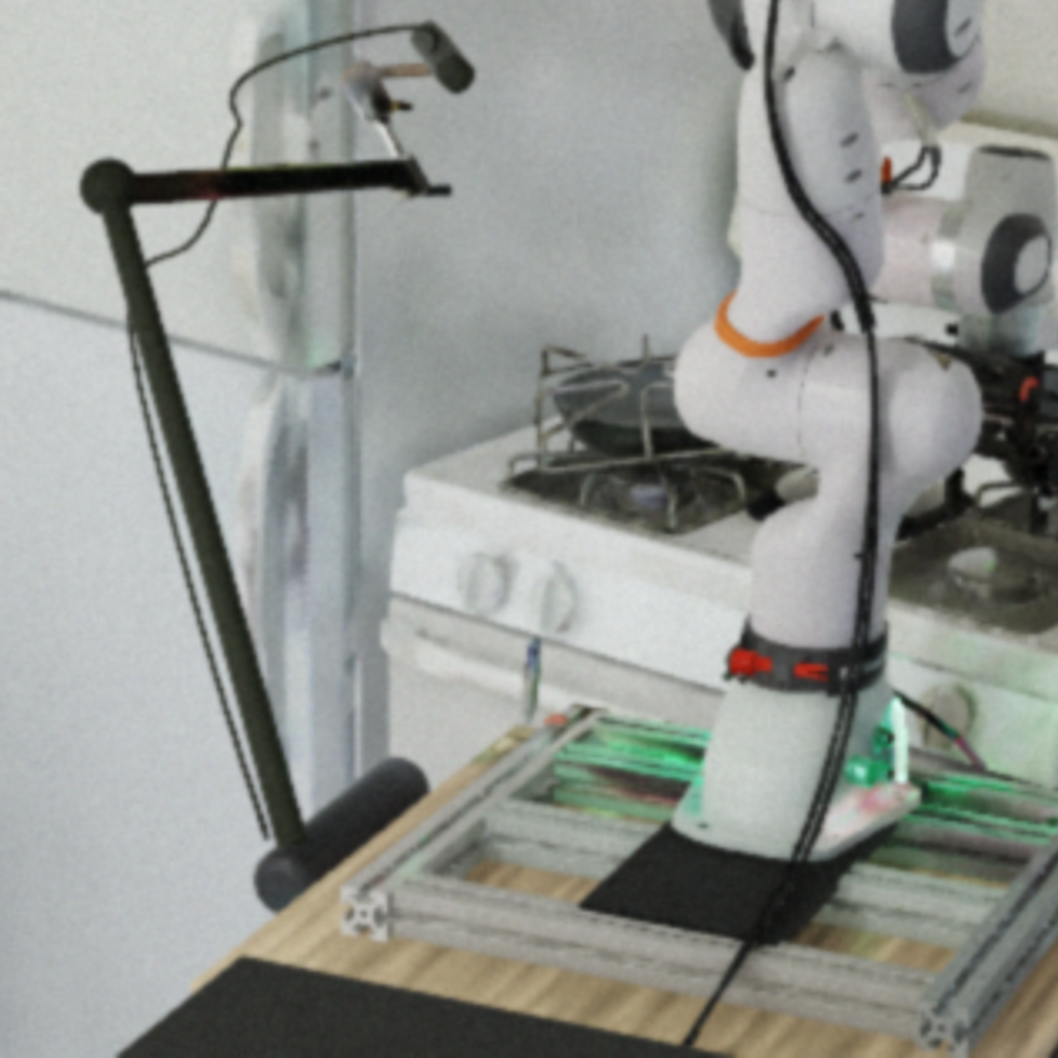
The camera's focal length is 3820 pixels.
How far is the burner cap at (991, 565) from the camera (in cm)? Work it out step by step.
True size ~ 8.2 cm
Opposite edges: (947, 565), (1037, 565)
Size in the image = 1037 - 947 = 90 px
Distance = focal length * true size / size in the image = 3820 * 8.2 / 90 = 348.0 cm
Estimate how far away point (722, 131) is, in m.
4.006
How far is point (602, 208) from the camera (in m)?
3.862
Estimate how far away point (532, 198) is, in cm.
376.5
